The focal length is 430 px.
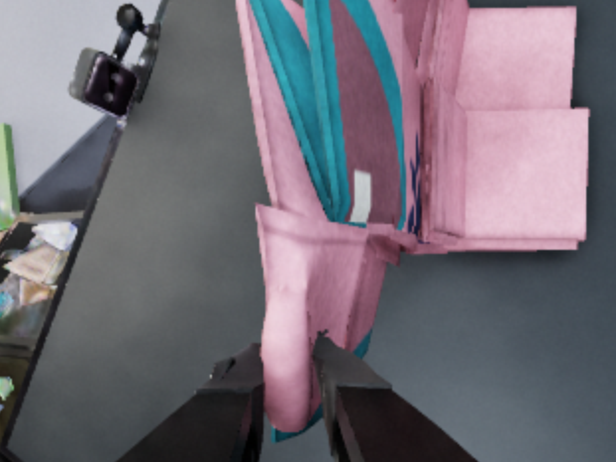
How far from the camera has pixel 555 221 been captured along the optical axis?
0.932ft

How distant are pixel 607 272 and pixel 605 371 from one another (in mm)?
67

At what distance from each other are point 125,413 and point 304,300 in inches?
14.88

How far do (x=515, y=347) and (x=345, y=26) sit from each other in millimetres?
257

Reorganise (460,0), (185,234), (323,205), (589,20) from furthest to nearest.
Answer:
(185,234)
(589,20)
(460,0)
(323,205)

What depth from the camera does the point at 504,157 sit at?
0.290 metres

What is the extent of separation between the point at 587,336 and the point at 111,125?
1.058m

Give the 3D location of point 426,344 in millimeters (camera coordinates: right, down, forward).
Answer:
(90, 88, 325)

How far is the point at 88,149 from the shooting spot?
1.077 m

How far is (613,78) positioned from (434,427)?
0.321 m

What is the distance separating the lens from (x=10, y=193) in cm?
103.9

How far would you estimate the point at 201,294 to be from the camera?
38.7 cm

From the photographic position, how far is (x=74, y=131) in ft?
3.327

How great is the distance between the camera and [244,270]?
376mm

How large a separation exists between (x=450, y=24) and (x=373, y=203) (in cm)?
16.7

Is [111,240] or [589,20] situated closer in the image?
[589,20]

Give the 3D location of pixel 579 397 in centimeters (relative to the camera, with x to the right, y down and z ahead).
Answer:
(18.6, 11.6, 29.3)

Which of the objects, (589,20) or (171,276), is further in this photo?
(171,276)

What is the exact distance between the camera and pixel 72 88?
1.272ft

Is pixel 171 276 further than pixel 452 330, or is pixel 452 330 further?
pixel 171 276

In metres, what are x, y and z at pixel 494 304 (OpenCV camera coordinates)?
(0.135, 0.055, 0.314)

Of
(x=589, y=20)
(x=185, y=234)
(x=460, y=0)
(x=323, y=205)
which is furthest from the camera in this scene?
(x=185, y=234)

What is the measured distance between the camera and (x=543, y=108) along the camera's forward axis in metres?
0.304
